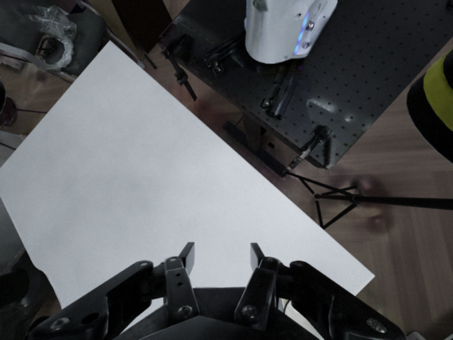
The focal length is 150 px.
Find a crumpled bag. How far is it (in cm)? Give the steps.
Pixel: (62, 28)
Endpoints: (50, 30), (60, 9)
Apparent size = √((60 − 50)² + (30 − 9)²) = 23 px
Actual size ≈ 15.2 cm
Distance = focal length × actual size ÷ apparent size = 150 × 15.2 ÷ 23 = 99.1 cm
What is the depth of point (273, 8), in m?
0.274
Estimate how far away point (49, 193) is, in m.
0.602
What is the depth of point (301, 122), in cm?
38.6
